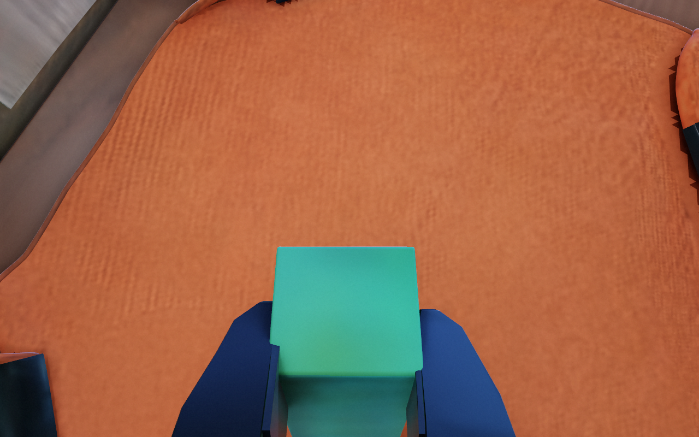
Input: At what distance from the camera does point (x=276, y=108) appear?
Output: 23.0 centimetres.
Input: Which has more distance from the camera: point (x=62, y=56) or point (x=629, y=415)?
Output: Point (x=62, y=56).
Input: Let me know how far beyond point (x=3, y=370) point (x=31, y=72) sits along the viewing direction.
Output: 3.5 centimetres.
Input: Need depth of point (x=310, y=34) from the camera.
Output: 23.9 centimetres.
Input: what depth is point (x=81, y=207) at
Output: 21.7 centimetres.
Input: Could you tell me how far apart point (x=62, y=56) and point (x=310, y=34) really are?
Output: 10.7 centimetres.
